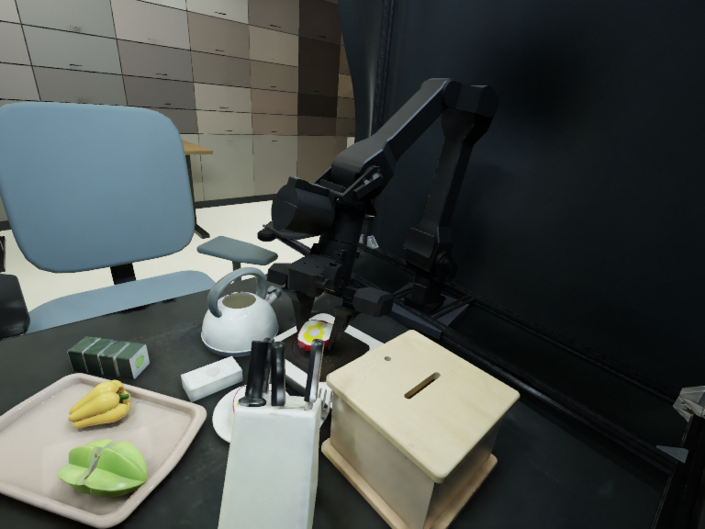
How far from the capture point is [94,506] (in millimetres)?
345

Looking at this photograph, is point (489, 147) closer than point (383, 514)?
No

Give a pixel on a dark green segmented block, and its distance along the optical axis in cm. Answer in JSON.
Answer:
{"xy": [132, 365], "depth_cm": 49.5}

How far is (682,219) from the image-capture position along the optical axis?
1.655 feet

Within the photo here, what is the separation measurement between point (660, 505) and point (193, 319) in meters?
0.696

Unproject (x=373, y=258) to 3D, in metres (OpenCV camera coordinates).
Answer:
(0.057, -0.016, 0.976)

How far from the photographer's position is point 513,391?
380 millimetres

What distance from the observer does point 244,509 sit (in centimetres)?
28.7

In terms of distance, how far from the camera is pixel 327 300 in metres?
0.745

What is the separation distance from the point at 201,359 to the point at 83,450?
20.6 cm

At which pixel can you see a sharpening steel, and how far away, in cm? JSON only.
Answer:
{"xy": [252, 377], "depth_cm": 31.1}

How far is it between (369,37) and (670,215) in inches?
30.62

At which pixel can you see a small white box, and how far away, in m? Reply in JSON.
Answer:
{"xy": [200, 388], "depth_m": 0.473}

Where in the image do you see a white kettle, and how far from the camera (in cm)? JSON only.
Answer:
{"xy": [241, 318], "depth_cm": 55.5}

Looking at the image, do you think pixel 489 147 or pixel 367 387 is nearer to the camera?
pixel 367 387

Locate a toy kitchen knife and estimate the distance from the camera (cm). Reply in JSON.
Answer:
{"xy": [278, 398], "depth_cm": 30.9}

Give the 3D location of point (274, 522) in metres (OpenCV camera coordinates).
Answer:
(-0.062, 0.207, 0.285)

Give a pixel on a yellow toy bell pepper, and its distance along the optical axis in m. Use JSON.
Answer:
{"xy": [98, 404], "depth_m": 0.409}

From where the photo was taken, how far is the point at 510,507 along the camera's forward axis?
14.91 inches

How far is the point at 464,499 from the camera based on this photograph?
0.372 meters

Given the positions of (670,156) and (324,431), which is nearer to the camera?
(324,431)

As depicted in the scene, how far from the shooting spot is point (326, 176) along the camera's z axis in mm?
504

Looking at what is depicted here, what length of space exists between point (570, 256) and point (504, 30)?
1.401 feet
